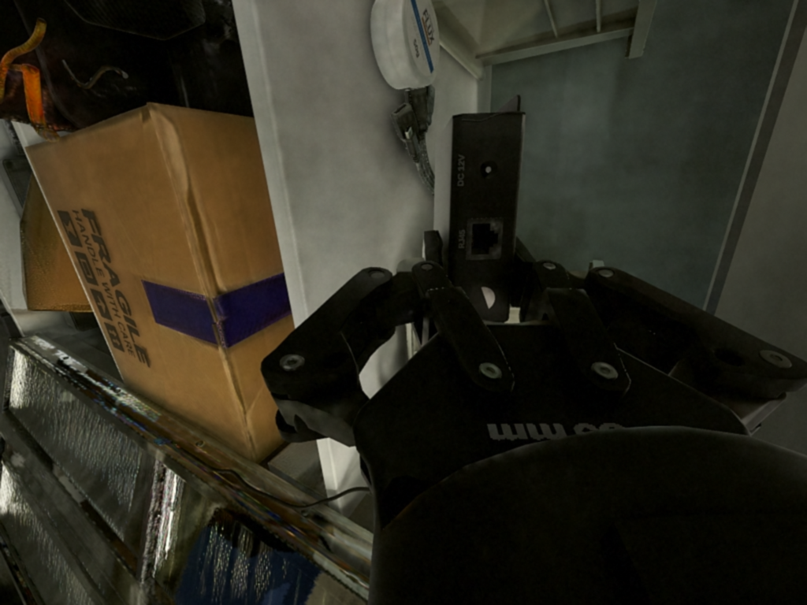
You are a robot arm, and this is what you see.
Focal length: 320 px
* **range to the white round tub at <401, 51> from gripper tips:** 16.8 cm
